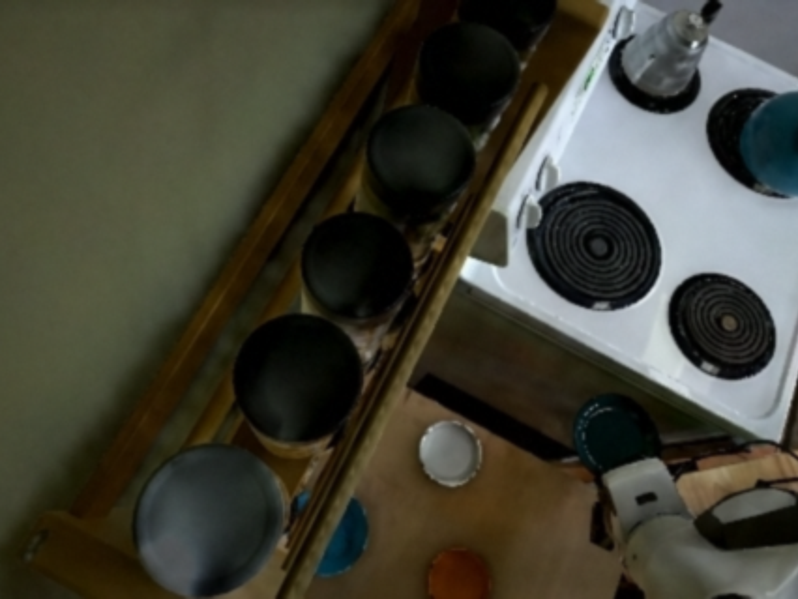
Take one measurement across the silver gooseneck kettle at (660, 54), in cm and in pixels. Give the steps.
Real size ≈ 12.8 cm
Opposite edges: (635, 37), (691, 76)
Apparent size = √((691 − 635)² + (76 − 37)²) = 68 px
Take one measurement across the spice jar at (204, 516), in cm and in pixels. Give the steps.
Real size ≈ 4.2 cm
Opposite edges: (156, 468), (259, 570)
Apparent size = √((259 − 156)² + (570 − 468)²) = 145 px
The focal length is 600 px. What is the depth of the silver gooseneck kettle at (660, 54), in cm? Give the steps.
Depth = focal length × real size ÷ apparent size = 600 × 12.8 ÷ 68 = 112.9 cm
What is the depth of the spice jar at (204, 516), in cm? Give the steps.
Depth = focal length × real size ÷ apparent size = 600 × 4.2 ÷ 145 = 17.4 cm
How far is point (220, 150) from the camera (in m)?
0.198
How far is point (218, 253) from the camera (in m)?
0.246
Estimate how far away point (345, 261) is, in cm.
22.1
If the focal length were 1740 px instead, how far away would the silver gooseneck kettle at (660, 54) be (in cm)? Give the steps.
Depth = focal length × real size ÷ apparent size = 1740 × 12.8 ÷ 68 = 327.5 cm
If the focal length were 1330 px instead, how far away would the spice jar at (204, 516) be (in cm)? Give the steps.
Depth = focal length × real size ÷ apparent size = 1330 × 4.2 ÷ 145 = 38.5 cm
